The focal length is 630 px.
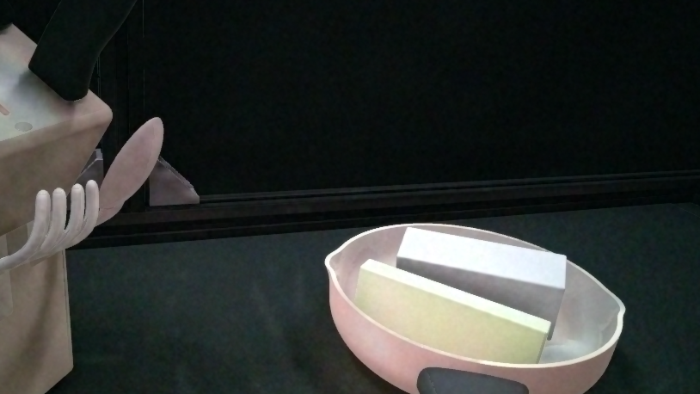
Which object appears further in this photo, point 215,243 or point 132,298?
point 215,243

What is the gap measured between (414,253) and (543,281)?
5.3 centimetres

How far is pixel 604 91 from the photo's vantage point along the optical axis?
45.7 cm

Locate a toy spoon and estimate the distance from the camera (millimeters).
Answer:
(118, 187), 177 millimeters

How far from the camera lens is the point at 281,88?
1.165ft

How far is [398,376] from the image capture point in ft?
0.711

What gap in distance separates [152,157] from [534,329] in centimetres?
14.7

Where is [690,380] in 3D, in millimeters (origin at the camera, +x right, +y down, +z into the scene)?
(141, 76, 268)

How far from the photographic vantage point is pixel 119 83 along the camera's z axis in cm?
29.9

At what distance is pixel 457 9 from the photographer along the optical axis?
0.384 meters

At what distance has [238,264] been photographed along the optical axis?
318 mm

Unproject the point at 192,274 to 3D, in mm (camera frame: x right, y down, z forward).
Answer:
(-77, 38, 302)

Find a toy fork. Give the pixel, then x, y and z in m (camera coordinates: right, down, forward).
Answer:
(78, 225), at (-0.057, 0.006, 0.130)

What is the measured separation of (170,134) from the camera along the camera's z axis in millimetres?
338

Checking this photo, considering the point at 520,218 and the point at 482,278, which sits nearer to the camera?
the point at 482,278

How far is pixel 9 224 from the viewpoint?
171 millimetres

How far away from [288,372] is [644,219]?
0.314 m

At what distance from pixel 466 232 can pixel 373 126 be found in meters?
0.110

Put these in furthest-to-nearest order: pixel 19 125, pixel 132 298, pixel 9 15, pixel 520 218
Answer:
pixel 520 218
pixel 132 298
pixel 9 15
pixel 19 125
